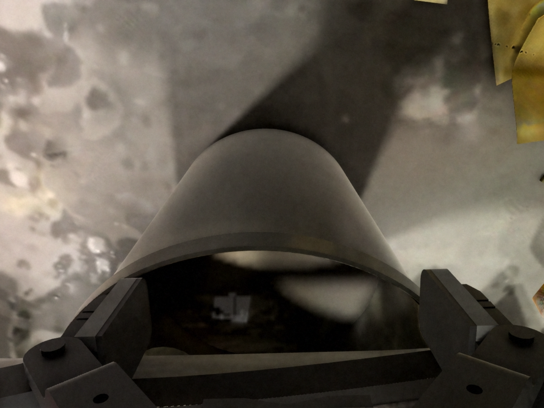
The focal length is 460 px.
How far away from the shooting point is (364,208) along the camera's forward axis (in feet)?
0.971

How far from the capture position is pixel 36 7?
33.1cm

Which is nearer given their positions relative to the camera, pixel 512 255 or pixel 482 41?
pixel 482 41

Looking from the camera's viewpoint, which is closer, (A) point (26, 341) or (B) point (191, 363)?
(B) point (191, 363)

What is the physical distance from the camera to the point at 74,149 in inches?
15.08

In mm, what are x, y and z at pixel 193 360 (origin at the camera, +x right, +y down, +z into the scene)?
(-28, 56, 166)

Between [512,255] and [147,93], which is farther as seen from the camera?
[512,255]

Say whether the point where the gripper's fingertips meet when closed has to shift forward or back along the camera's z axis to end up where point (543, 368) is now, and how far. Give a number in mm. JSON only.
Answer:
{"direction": "back", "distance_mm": 63}

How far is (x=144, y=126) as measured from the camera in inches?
14.70

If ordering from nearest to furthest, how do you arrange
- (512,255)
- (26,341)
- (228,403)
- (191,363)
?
(228,403) → (191,363) → (512,255) → (26,341)

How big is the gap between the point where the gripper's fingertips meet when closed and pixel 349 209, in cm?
11.2

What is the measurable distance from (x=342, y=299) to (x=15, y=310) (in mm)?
335

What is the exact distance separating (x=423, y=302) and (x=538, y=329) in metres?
0.415

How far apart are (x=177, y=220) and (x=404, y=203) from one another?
240 mm

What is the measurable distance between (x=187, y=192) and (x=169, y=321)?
4.89 inches

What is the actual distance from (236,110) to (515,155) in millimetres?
234

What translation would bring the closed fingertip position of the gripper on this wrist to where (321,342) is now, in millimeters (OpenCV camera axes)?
(35, 79, 211)

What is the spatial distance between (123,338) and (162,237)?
98 mm

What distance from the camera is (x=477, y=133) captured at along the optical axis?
1.232 ft

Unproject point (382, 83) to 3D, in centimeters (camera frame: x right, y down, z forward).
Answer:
(8.5, -9.3, 35.6)

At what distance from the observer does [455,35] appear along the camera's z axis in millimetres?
340

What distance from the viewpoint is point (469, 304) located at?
0.382 ft

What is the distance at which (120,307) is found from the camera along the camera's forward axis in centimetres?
12.2

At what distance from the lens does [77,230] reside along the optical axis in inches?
16.55

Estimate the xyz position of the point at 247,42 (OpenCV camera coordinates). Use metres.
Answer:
(-0.018, -0.120, 0.342)

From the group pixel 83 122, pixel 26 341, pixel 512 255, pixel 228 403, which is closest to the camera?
pixel 228 403

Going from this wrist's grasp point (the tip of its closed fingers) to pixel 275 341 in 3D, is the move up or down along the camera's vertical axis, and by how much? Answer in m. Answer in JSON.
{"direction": "down", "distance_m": 0.079}
